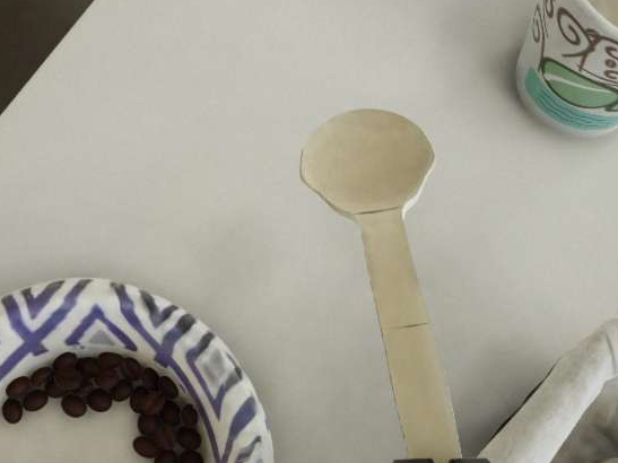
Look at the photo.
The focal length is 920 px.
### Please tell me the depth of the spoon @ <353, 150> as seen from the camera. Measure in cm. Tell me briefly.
About 26.6 centimetres from the camera.

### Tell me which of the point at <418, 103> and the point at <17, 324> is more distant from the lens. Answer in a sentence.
I think the point at <418, 103>.

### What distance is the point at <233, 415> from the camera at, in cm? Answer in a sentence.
I'd estimate 36.0 centimetres.

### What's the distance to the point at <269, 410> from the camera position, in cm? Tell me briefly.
Approximately 39.8 centimetres.

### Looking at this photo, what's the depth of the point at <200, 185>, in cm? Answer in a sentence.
It's about 42.4 centimetres away.

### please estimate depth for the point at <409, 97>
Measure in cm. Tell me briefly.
About 43.9 centimetres.

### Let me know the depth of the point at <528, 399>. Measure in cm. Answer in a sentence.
Its depth is about 36.5 centimetres.

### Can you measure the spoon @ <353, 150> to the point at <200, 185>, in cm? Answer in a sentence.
It comes to 17.0 centimetres.

